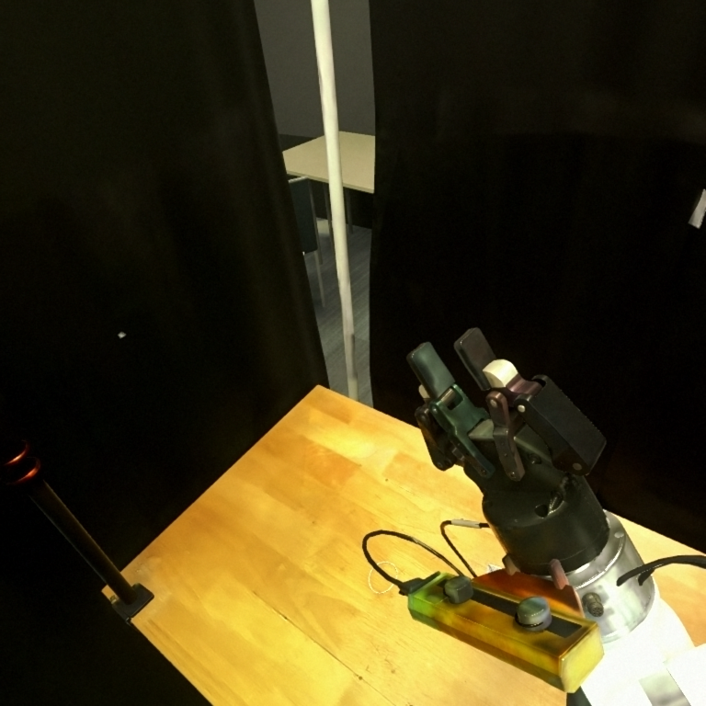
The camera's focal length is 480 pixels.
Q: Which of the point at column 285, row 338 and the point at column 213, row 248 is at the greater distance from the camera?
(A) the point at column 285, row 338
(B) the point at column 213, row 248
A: (A)
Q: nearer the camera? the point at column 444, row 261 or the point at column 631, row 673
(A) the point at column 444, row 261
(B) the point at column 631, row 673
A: (B)
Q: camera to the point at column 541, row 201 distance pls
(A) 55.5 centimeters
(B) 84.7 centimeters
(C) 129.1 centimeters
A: (B)
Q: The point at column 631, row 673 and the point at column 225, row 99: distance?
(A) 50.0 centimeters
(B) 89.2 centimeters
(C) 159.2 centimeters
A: (B)
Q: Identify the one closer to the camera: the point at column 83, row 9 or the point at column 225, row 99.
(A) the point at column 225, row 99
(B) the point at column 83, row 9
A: (B)
